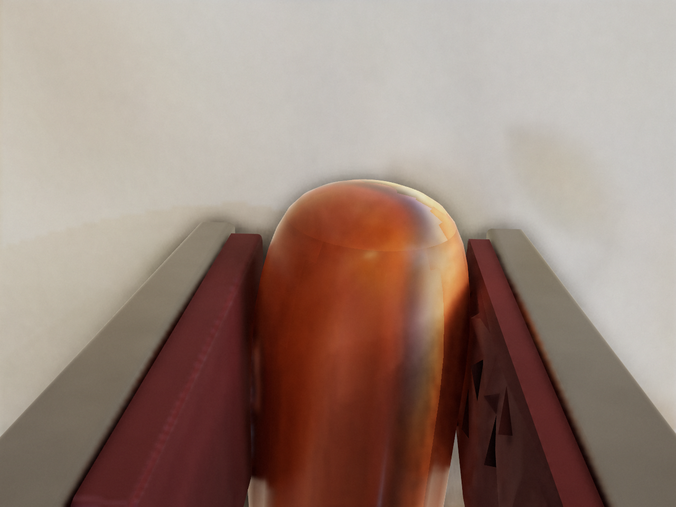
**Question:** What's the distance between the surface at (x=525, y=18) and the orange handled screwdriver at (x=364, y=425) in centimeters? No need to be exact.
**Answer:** 4 centimetres.

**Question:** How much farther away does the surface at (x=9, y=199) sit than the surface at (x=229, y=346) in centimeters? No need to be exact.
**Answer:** 2 centimetres.

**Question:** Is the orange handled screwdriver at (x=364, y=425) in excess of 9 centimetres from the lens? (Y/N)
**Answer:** N.

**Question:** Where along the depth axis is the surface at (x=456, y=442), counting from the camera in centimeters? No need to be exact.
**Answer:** 9 centimetres.

